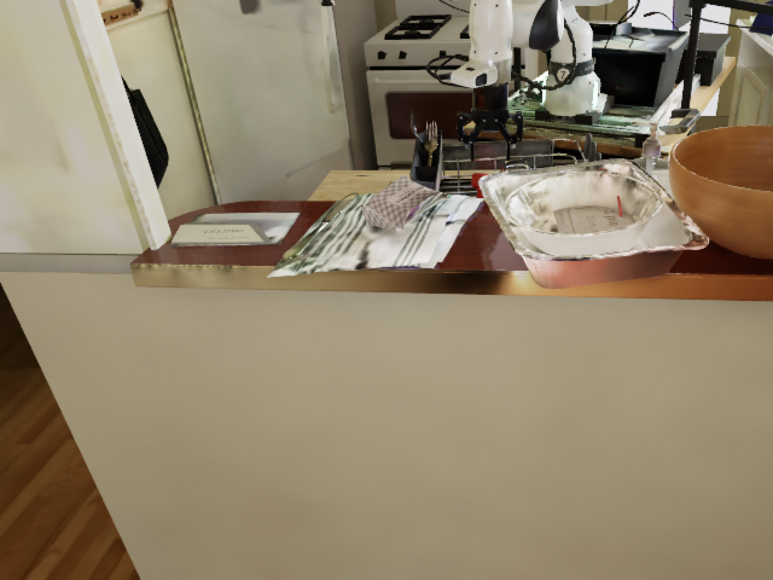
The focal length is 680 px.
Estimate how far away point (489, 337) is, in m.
1.081
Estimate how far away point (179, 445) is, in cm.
130.1
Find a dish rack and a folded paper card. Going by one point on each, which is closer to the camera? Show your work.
Dish rack: pixel (523, 154), depth ≈ 156.0 cm
Folded paper card: pixel (216, 232), depth ≈ 111.3 cm
Comparison: 111.3 < 156.0
Answer: folded paper card
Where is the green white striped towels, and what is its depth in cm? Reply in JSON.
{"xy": [434, 232], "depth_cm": 105.7}
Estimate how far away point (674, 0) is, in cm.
213.1
